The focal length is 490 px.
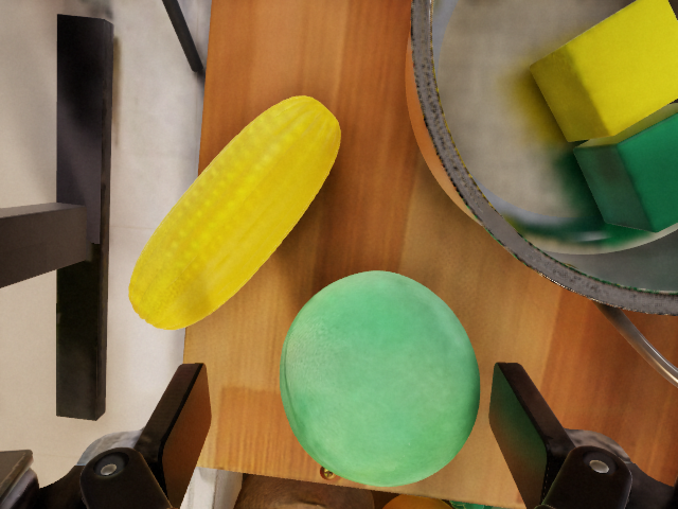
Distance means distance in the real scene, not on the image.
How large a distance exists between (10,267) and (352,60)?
1.860 ft

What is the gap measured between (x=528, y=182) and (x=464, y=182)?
0.239ft

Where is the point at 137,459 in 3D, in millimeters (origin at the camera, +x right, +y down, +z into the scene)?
(-40, 41, 98)

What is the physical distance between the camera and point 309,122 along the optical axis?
0.474ft

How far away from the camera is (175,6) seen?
62.1 cm

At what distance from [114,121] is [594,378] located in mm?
744

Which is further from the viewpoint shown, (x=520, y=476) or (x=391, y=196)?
(x=391, y=196)

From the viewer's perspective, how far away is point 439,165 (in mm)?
140

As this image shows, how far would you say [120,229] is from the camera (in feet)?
2.501

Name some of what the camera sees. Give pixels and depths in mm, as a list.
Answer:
- round green toy [413, 382]: 124 mm
- tripod stand [177, 21]: 637 mm
- yellow block [582, 85]: 138 mm
- long yellow toy [215, 257]: 147 mm

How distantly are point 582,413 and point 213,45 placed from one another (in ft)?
0.626

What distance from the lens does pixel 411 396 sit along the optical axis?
123 mm

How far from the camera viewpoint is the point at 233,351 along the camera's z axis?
0.185 m

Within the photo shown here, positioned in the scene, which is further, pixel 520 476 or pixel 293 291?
pixel 293 291

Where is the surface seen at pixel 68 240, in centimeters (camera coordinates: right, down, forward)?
(-37.9, -2.0, 68.2)

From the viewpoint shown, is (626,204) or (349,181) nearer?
(626,204)

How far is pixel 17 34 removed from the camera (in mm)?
717

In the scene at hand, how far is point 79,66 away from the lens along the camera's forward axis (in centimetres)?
68.7
